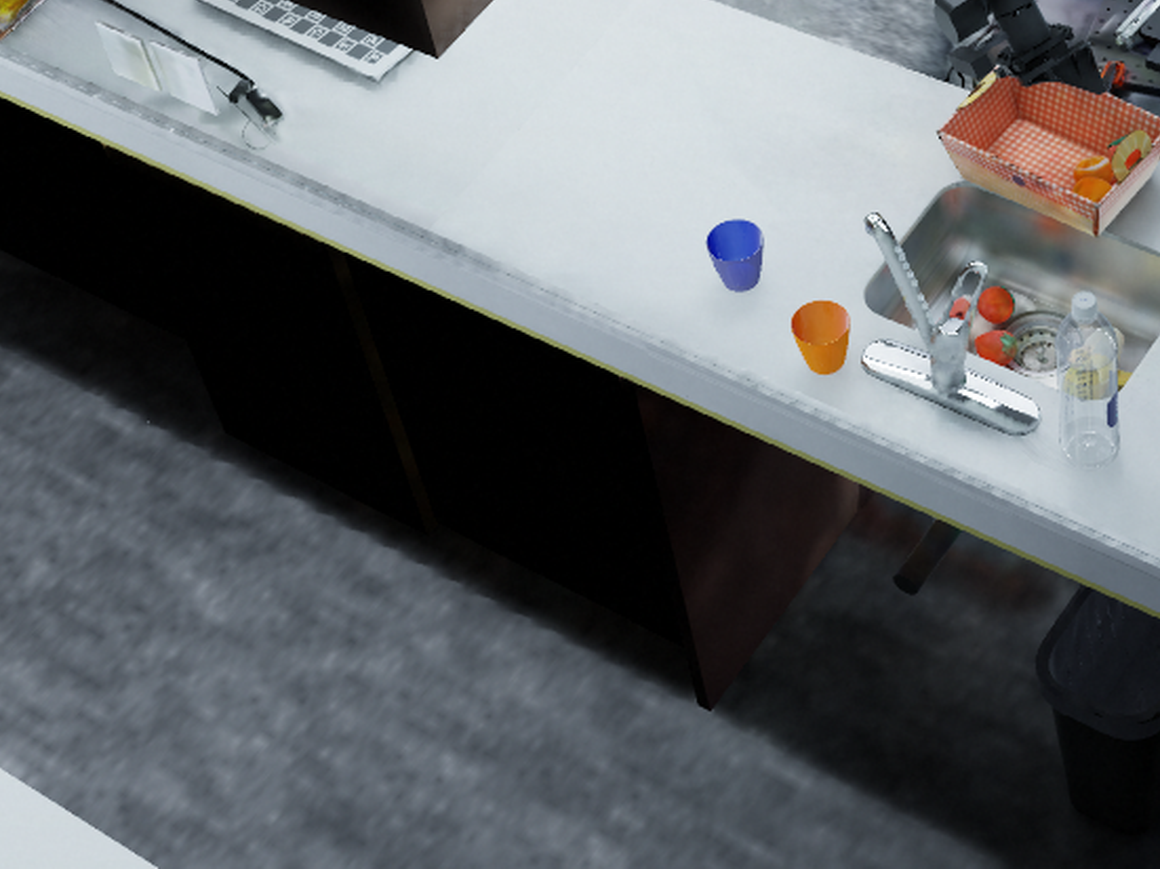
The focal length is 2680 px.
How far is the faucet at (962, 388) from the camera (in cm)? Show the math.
Actual size ≈ 25.4 cm
Edges: (865, 347), (1039, 421)
Size in pixels = sqrt((1039 - 865)^2 + (421 - 347)^2) = 189 px
Distance = focal length * actual size / size in pixels = 2680 * 25.4 / 189 = 360.2 cm
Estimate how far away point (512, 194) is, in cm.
383.9
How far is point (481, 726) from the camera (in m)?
4.290
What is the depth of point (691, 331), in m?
3.609
